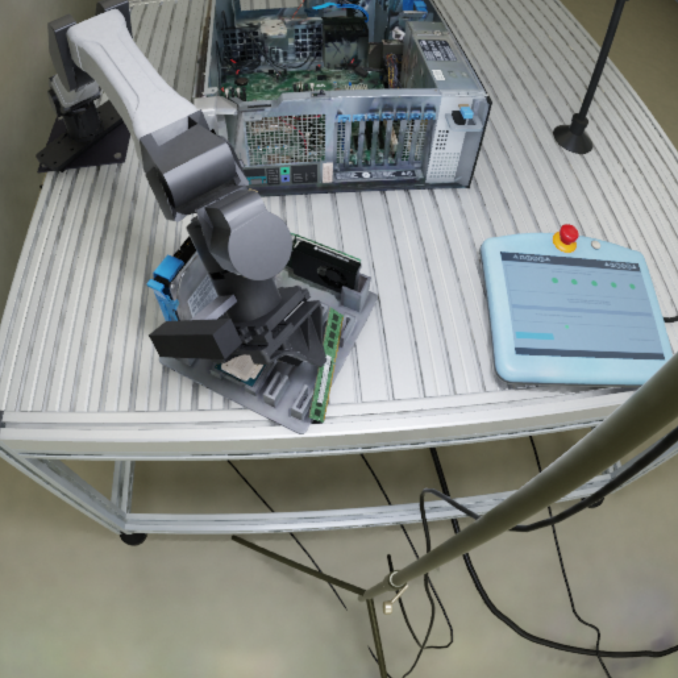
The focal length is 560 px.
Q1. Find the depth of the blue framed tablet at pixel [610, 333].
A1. Roughly 68 centimeters.

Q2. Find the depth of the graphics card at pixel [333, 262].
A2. Roughly 67 centimeters.

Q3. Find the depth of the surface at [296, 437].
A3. Roughly 65 centimeters.

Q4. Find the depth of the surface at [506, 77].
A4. Roughly 104 centimeters.

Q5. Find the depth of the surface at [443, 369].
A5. Roughly 70 centimeters.

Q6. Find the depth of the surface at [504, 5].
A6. Roughly 121 centimeters.

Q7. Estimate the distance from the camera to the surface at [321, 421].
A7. Roughly 65 centimeters.

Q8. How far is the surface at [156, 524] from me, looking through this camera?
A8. Roughly 114 centimeters.

